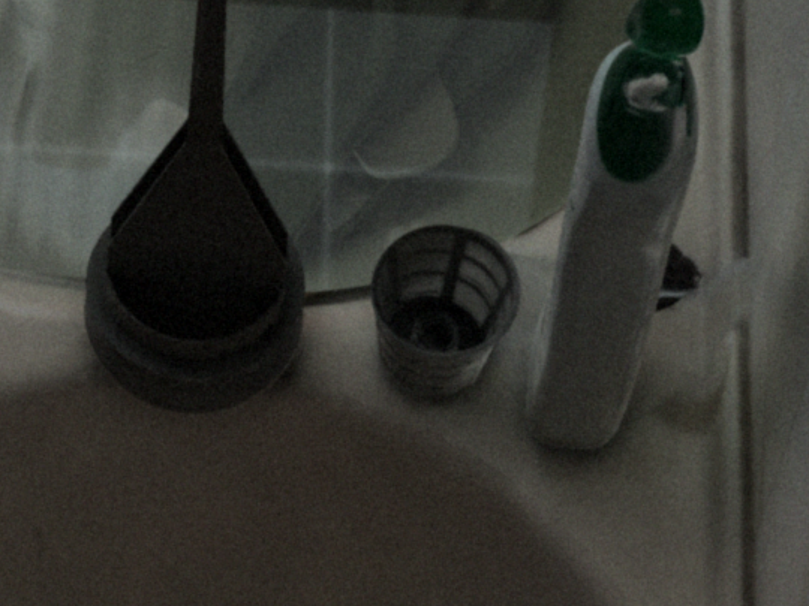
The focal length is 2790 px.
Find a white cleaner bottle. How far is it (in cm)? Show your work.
Location: (616, 156)
Endpoints: (568, 200), (676, 225)
Size in the image = sqrt((676 - 568)^2 + (225 - 200)^2) = 111 px
Physical size ≈ 4.5 cm
Depth = focal length * physical size / size in the image = 2790 * 4.5 / 111 = 113.1 cm
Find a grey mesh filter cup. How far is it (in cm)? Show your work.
Location: (420, 310)
Endpoints: (391, 376), (481, 233)
Size in the image = sqrt((481 - 391)^2 + (376 - 233)^2) = 169 px
Physical size ≈ 7.7 cm
Depth = focal length * physical size / size in the image = 2790 * 7.7 / 169 = 127.1 cm
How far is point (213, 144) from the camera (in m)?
1.124
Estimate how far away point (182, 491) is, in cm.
129.3
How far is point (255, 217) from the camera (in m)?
1.167
